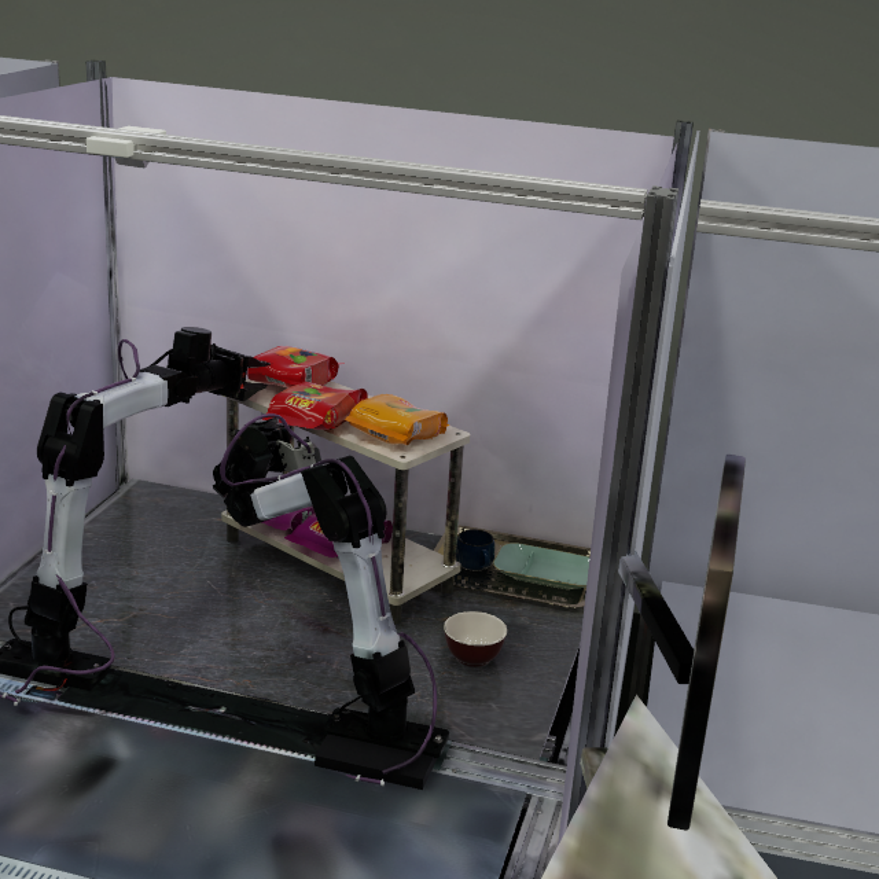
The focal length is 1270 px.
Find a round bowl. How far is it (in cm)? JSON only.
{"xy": [469, 639], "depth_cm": 237.2}
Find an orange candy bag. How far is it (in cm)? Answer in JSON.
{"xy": [400, 423], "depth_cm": 230.5}
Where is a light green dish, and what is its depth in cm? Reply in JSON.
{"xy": [534, 572], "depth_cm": 264.0}
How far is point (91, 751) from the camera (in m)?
2.02
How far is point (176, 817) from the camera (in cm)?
188.6
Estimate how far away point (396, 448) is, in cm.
233.6
